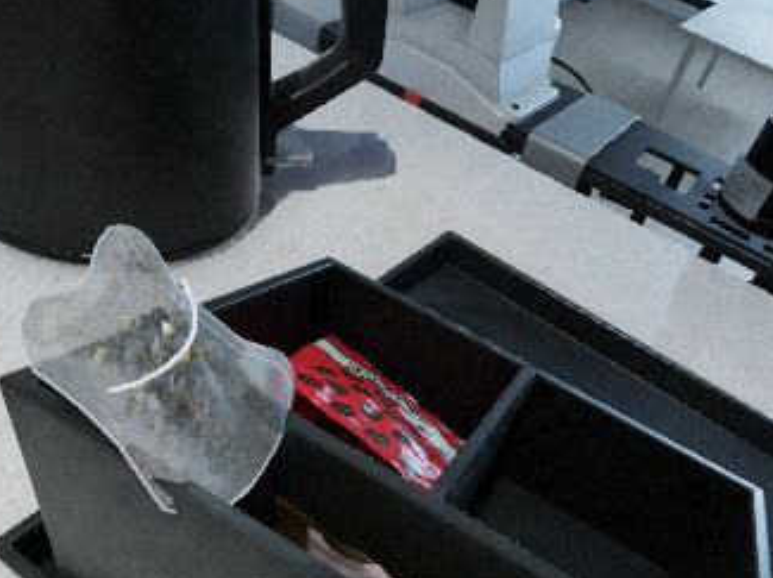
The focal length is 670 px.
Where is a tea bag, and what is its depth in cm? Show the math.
Location: (224, 436)
Edges: (81, 280), (261, 473)
Apparent size = √((261 − 81)² + (473 − 280)²) = 264 px
Real size ≈ 5.1 cm
Distance from the camera = focal length × real size ÷ apparent size = 670 × 5.1 ÷ 264 = 12.9 cm
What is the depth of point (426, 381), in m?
0.239
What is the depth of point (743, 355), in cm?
36.4
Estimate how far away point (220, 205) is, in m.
0.295
